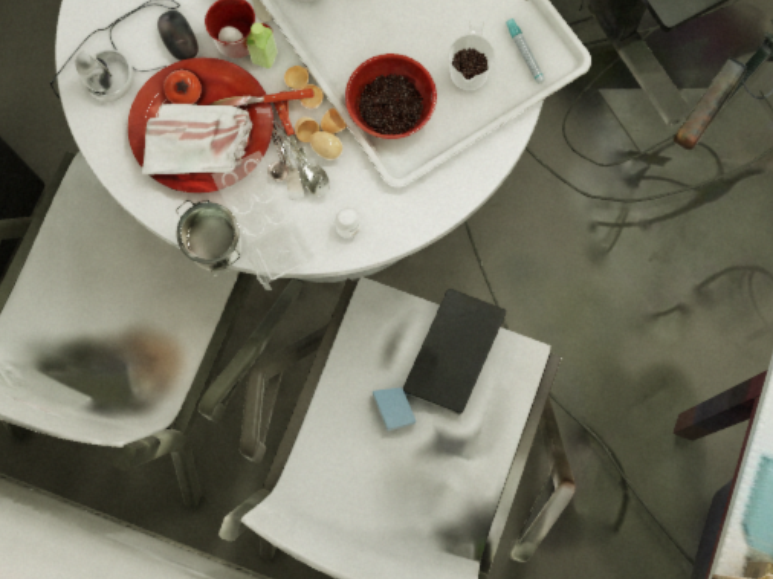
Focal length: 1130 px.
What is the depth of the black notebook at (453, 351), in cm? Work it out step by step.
Physical size: about 22.7 cm
Opposite edges: (431, 404), (477, 298)
Size in the image = sqrt((477 - 431)^2 + (404 - 298)^2) = 116 px
Distance = focal length * physical size / size in the image = 1130 * 22.7 / 116 = 221.1 cm
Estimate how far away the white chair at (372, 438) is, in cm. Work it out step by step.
Physical size: about 61.8 cm
Opposite edges: (246, 390), (561, 511)
Size in the image = sqrt((561 - 246)^2 + (511 - 390)^2) = 337 px
Distance = focal length * physical size / size in the image = 1130 * 61.8 / 337 = 207.2 cm
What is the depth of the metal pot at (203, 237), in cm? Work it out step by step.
Physical size: about 10.6 cm
Opposite edges: (175, 233), (239, 233)
Size in the image = 239 - 175 = 64 px
Distance = focal length * physical size / size in the image = 1130 * 10.6 / 64 = 187.2 cm
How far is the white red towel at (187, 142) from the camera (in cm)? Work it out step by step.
Physical size: about 16.3 cm
Opposite edges: (145, 142), (239, 142)
Size in the image = 239 - 145 = 94 px
Distance = focal length * physical size / size in the image = 1130 * 16.3 / 94 = 195.9 cm
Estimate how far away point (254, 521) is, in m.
1.842
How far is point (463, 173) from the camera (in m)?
2.047
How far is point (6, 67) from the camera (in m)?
2.844
